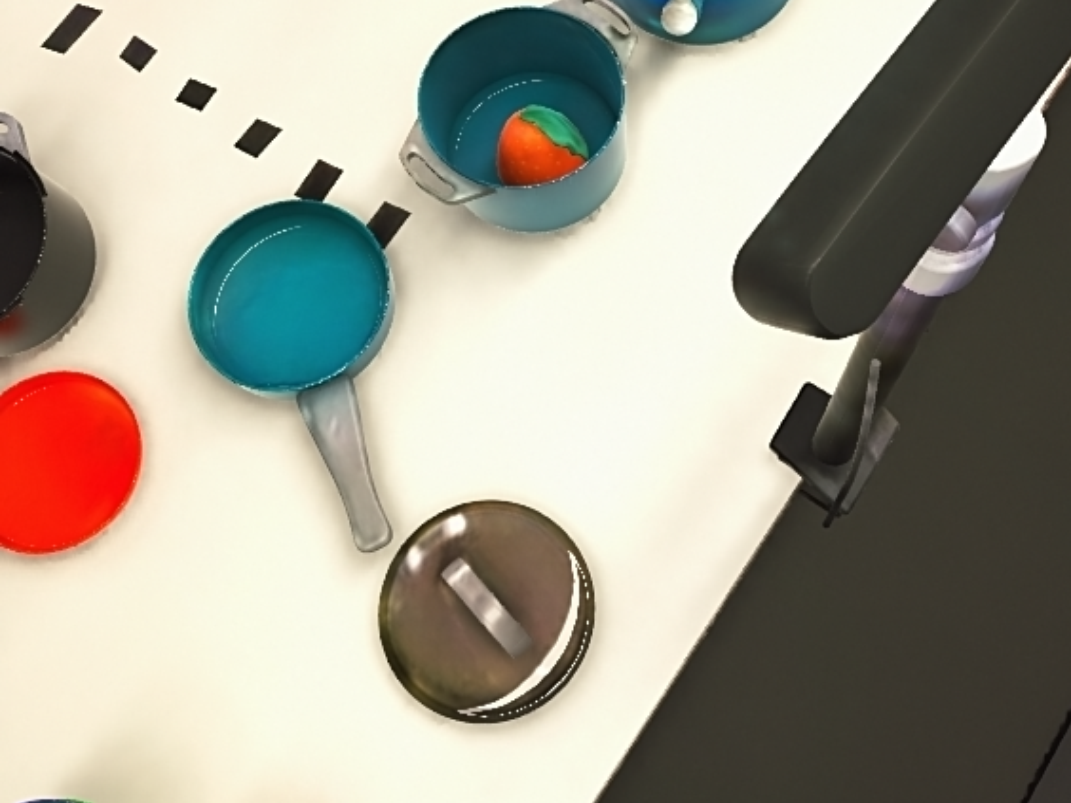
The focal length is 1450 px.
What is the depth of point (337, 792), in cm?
72.7
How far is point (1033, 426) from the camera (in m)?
1.542
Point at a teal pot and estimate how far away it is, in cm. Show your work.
Pixel: (471, 97)
Opposite edges: (493, 224), (557, 0)
Size in pixels = sqrt((557 - 493)^2 + (224 - 0)^2) = 233 px
Real size: about 13.0 cm
Distance = focal length * real size / size in pixels = 1450 * 13.0 / 233 = 80.9 cm
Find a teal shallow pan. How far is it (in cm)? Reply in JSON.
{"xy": [293, 262], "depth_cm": 83.4}
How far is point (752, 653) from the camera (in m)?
1.470
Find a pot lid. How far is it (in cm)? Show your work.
Pixel: (511, 574)
Opposite edges: (487, 499), (487, 722)
Size in pixels = 722 - 499 = 223 px
Real size: about 11.2 cm
Distance = focal length * real size / size in pixels = 1450 * 11.2 / 223 = 72.8 cm
